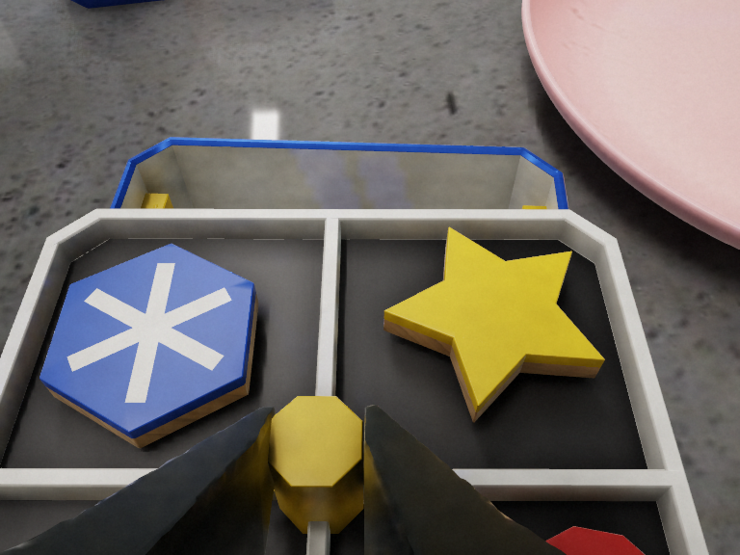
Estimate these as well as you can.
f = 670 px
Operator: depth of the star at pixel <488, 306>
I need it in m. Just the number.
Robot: 0.116
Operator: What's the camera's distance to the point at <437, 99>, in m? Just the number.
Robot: 0.264
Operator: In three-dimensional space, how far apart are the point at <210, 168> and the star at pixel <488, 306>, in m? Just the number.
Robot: 0.107
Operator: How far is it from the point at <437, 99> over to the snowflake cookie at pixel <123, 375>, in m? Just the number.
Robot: 0.191
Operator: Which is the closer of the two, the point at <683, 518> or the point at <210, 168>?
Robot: point at <683, 518>
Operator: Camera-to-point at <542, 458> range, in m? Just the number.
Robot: 0.108
